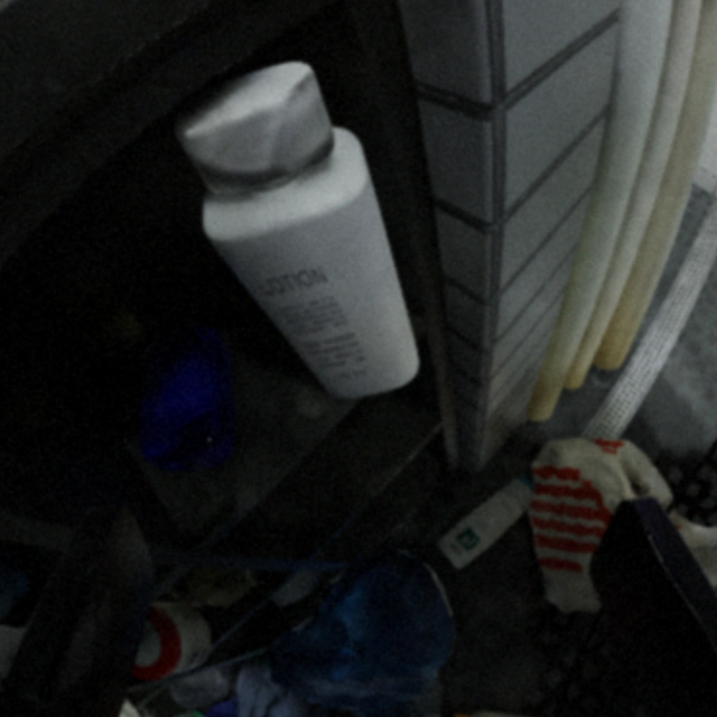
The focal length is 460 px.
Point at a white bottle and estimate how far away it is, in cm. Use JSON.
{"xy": [252, 132], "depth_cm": 13.5}
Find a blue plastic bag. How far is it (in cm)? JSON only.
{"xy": [372, 615], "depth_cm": 59.0}
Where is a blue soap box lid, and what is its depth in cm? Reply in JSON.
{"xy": [174, 418], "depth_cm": 30.8}
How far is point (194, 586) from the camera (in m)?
0.484
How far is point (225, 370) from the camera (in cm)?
33.3
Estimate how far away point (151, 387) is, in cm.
32.5
